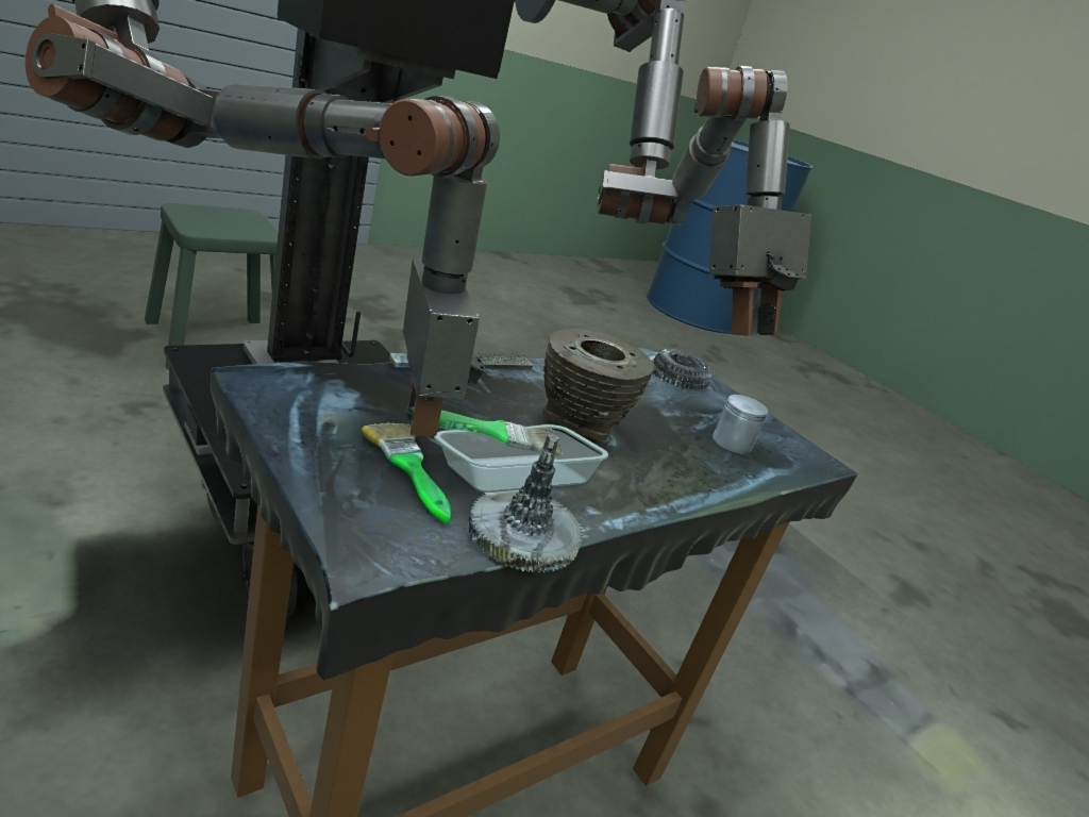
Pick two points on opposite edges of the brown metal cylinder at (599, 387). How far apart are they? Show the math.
True size ≈ 12.1 cm
Endpoints: (544, 362), (635, 404)
Size in pixels = sqrt((635 - 544)^2 + (404 - 362)^2) = 100 px
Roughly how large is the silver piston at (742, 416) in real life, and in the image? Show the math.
True size ≈ 7.8 cm
Endpoints: (729, 449), (751, 398)
Size in pixels = sqrt((751 - 729)^2 + (449 - 398)^2) = 56 px
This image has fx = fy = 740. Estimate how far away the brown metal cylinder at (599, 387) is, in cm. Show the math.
Distance = focal length * true size / size in pixels = 740 * 12.1 / 100 = 89.5 cm
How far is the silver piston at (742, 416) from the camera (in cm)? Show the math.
Distance = focal length * true size / size in pixels = 740 * 7.8 / 56 = 103.1 cm
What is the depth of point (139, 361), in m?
2.153
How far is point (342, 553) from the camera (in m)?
0.633
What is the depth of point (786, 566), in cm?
207.8
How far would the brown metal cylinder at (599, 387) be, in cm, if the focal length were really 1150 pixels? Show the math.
Distance = focal length * true size / size in pixels = 1150 * 12.1 / 100 = 139.2 cm
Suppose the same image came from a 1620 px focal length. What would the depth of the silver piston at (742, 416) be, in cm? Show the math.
Distance = focal length * true size / size in pixels = 1620 * 7.8 / 56 = 225.6 cm
